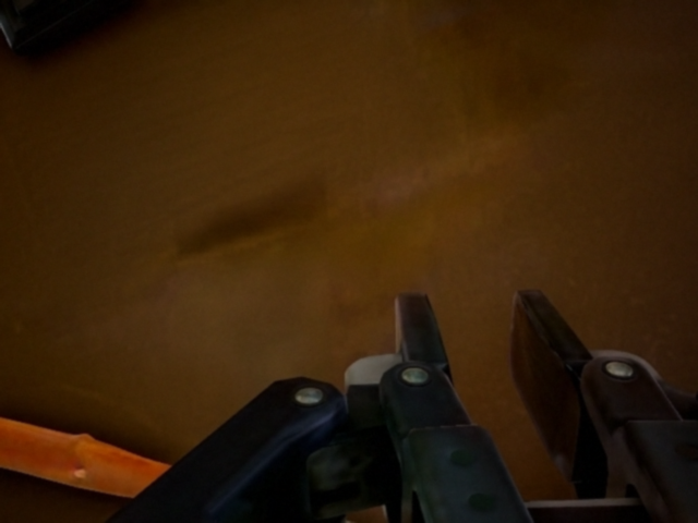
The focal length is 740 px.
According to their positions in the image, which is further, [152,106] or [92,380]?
[152,106]

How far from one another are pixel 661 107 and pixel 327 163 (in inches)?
5.16

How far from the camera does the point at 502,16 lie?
0.304 meters

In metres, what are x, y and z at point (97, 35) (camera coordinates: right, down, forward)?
(-0.112, -0.101, 0.330)

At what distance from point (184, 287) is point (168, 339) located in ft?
0.071

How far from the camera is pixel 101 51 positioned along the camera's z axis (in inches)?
12.91

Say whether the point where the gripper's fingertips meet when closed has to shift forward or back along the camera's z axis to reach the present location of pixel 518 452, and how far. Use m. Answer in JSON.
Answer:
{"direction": "forward", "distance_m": 0.087}

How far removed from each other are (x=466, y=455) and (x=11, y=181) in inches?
10.99

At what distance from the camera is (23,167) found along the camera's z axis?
31.9 cm

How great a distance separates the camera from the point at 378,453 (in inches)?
4.84

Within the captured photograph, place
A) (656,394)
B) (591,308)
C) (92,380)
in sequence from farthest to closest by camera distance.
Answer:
(92,380) → (591,308) → (656,394)

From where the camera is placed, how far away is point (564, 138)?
28.7 cm

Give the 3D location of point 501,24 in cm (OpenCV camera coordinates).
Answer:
(6.2, -9.7, 30.3)

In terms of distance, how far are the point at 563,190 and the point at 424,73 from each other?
0.074 metres

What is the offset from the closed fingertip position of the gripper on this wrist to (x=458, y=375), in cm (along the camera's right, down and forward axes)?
(1.3, 2.5, 9.7)

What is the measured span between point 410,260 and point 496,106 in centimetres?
7.2

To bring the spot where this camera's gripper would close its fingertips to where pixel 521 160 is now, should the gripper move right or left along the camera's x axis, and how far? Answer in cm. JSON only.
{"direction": "right", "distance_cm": 4.0}

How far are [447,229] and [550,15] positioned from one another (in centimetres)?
9.9

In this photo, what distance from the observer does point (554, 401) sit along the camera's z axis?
142 mm

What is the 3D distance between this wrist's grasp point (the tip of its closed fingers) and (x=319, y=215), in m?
0.131

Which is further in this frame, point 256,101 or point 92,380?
point 256,101

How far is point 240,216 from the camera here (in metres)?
0.299

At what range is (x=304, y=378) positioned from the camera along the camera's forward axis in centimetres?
12.6

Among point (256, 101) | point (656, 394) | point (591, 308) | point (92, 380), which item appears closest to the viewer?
point (656, 394)

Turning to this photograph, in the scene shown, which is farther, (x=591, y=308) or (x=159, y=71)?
(x=159, y=71)

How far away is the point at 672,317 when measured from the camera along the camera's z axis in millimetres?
264

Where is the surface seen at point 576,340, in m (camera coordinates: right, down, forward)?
(0.044, 0.015, 0.144)
